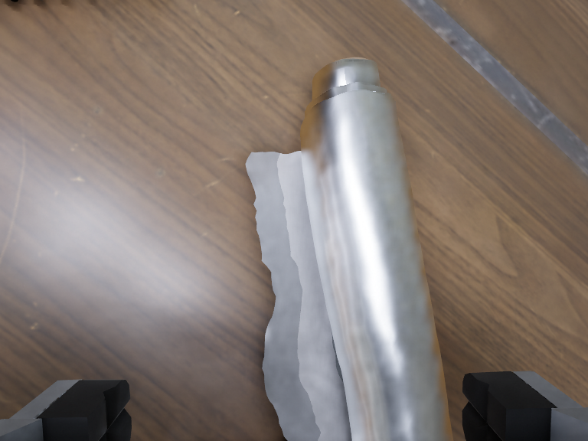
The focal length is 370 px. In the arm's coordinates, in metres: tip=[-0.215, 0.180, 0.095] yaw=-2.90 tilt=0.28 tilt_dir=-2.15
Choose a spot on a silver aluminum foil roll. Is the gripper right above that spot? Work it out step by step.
Silver aluminum foil roll: at (362, 217)
Going straight down, the gripper lands at: (251, 326)
Error right in the image ~ 0.045 m
Error up in the image ~ 0.052 m
Image right, in the arm's axes = (cos(yaw), sin(yaw)) = (cos(-2.90), sin(-2.90)) = (-0.971, -0.239)
Image up, in the arm's axes = (-sin(yaw), cos(yaw)) = (0.239, -0.971)
Move = error right * image right + error up * image up = 0.045 * (-0.971, -0.239) + 0.052 * (0.239, -0.971) = (-0.031, -0.061) m
Target = tip + move = (-0.215, 0.180) + (-0.031, -0.061) = (-0.246, 0.119) m
Length of the move = sqrt((-0.031)**2 + (-0.061)**2) = 0.068 m
Lined up (within 0.02 m)? 0.068 >= 0.02, so no
